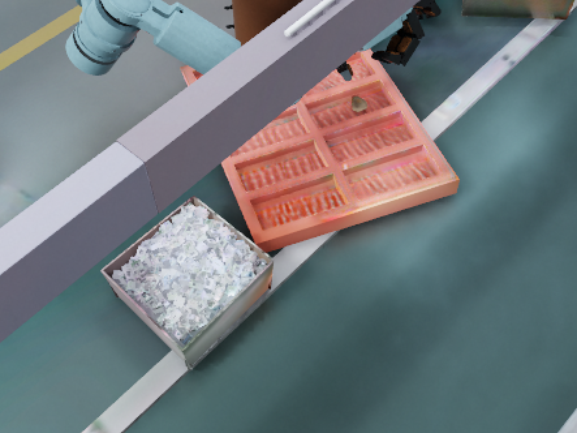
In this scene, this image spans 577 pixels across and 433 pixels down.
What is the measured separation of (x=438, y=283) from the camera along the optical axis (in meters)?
1.12

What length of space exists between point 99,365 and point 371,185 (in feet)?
1.70

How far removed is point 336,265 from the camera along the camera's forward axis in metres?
1.14

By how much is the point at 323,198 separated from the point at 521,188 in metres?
0.32

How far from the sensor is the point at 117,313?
3.557ft

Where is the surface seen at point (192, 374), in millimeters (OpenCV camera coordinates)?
(-144, 229, 1034)

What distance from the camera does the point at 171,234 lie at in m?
1.08

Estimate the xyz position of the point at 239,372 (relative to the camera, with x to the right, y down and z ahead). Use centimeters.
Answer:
(-7.6, 22.4, 103.7)

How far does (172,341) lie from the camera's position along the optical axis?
0.97 metres

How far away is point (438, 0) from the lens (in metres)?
1.50

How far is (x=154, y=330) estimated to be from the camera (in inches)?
41.31

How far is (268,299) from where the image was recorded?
1108 mm

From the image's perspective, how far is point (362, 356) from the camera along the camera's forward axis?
105.2 cm

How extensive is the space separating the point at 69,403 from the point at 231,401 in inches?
9.10

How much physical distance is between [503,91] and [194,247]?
0.66 metres

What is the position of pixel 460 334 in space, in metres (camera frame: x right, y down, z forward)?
(0.239, 0.168, 1.073)
